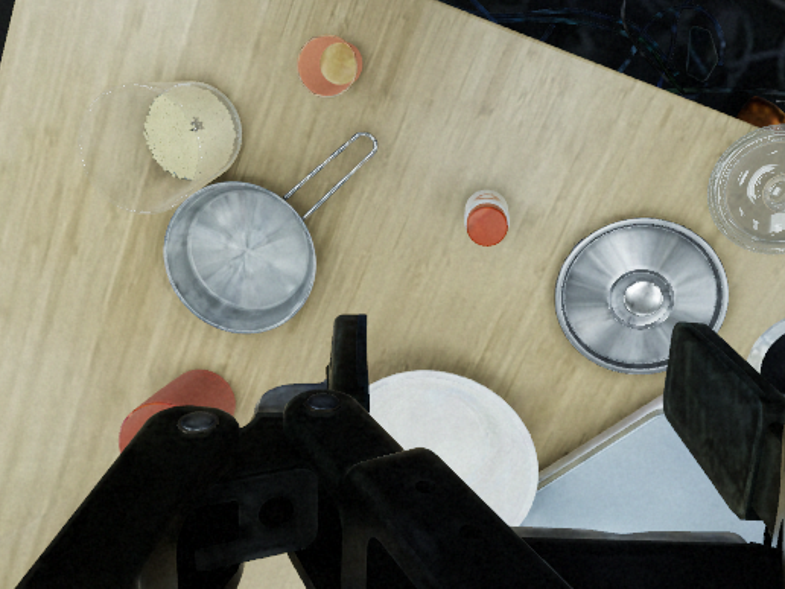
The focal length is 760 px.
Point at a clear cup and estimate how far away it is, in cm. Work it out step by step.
Pixel: (125, 178)
Edge pixels: (79, 150), (240, 145)
Apparent size = √((240 - 79)² + (150 - 145)²) = 161 px
Physical size ≈ 11.6 cm
Depth = focal length × physical size / apparent size = 760 × 11.6 / 161 = 54.8 cm
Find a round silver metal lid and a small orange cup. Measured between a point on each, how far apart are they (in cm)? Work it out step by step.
Round silver metal lid: at (606, 273), depth ≈ 55.1 cm
Small orange cup: at (308, 63), depth ≈ 52.9 cm
Gap in the image plane ≈ 26.1 cm
Depth gap = 55.1 - 52.9 = 2.2 cm
Total distance = √(gap in the image plane² + depth gap²) = √(26.1² + 2.2²) = 26.2 cm
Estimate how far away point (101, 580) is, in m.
0.08
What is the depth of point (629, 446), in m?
0.56
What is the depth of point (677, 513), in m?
0.57
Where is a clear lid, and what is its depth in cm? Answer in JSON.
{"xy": [765, 186], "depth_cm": 50.4}
